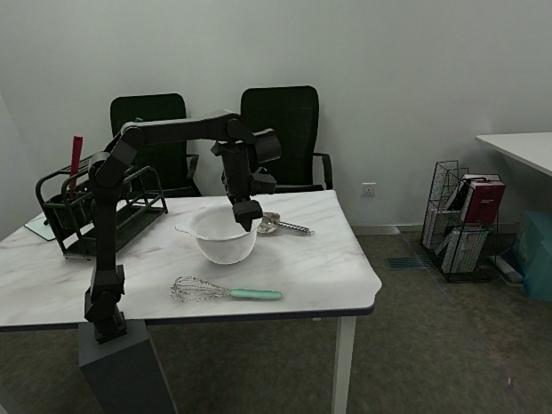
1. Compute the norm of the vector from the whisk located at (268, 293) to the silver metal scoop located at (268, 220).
1.3 feet.
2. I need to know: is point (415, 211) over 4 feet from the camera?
Yes.
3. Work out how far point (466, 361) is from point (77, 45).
8.6 feet.
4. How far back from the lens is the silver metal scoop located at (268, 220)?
3.8 feet.
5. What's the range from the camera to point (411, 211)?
7.4 feet.
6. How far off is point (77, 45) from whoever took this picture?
6.3 feet.
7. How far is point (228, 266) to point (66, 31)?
6.0 feet.
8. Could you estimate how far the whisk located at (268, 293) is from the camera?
2.6 feet.
